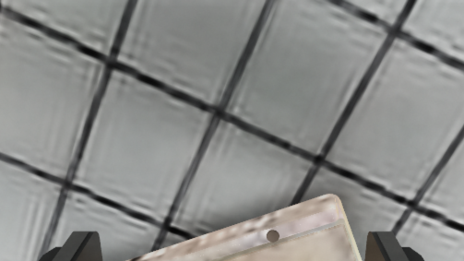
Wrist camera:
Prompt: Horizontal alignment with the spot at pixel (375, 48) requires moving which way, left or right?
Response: Right

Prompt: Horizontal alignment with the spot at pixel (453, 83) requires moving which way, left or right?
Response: Right

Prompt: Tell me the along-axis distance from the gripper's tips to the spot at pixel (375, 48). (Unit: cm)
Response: Around 1.4 centimeters

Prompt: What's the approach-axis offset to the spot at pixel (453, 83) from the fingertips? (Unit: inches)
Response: Around 0.5 inches

